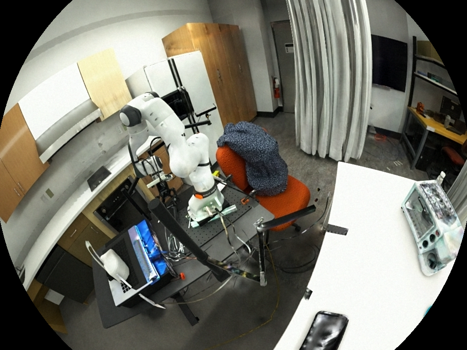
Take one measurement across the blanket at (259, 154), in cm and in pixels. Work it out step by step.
True size ≈ 28.7 cm
Edges: (245, 166), (276, 140)
Size in the image = √((276 − 245)² + (166 − 140)²) = 40 px
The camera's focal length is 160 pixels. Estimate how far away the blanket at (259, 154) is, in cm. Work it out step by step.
Distance = focal length × true size ÷ size in the image = 160 × 28.7 ÷ 40 = 114.8 cm
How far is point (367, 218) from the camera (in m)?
0.61
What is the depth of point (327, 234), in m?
0.63
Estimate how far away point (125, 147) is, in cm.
184.6
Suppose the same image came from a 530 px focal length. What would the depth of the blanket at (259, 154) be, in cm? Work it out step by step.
Distance = focal length × true size ÷ size in the image = 530 × 28.7 ÷ 40 = 380.3 cm
